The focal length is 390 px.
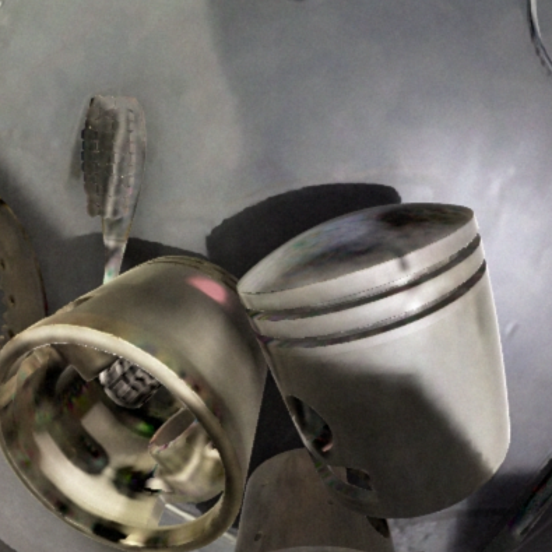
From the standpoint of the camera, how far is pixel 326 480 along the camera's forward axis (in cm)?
8.9

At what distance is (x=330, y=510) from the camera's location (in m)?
0.10

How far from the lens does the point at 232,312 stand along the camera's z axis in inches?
3.65

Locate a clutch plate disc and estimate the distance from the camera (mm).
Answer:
[7, 249], 123 mm

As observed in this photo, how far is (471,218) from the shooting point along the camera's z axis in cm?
6.8

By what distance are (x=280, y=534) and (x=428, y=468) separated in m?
0.05

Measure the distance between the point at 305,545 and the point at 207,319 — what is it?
0.07m

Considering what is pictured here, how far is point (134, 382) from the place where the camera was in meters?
0.10

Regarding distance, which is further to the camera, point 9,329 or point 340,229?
point 9,329

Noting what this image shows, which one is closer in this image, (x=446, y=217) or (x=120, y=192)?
(x=446, y=217)

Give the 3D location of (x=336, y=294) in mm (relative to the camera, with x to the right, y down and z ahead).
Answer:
(10, 3, 63)

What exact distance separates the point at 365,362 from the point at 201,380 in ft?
0.09

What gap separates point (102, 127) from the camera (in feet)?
0.32

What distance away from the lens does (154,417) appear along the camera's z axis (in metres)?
0.11

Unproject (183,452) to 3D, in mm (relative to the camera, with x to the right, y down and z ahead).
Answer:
(-22, 40, 82)

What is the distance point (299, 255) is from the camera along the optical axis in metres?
0.07

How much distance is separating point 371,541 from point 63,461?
0.09 m

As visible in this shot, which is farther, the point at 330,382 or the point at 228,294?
the point at 228,294
